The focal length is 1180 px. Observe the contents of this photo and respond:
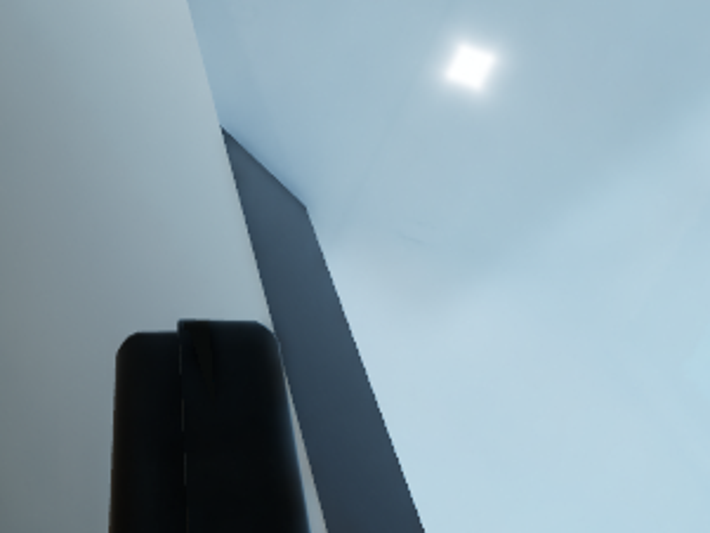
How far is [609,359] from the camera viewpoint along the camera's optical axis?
41.78 inches

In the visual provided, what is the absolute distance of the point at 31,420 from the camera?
106 mm

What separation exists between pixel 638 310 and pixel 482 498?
0.221m

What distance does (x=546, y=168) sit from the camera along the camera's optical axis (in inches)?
37.76

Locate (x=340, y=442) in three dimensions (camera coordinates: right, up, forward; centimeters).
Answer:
(-0.8, -8.7, 60.2)

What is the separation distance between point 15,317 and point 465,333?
36.01 inches

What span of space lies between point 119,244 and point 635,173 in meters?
0.854

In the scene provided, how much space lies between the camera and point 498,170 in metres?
0.952

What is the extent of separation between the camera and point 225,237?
0.232 meters

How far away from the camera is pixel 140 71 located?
253mm

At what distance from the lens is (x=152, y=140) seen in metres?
0.223

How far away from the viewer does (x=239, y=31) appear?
85.3cm

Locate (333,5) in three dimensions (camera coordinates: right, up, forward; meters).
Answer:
(-0.015, 0.189, 0.859)

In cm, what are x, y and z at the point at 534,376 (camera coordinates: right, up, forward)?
(14.8, -9.2, 105.5)

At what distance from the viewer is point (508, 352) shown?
3.406 feet
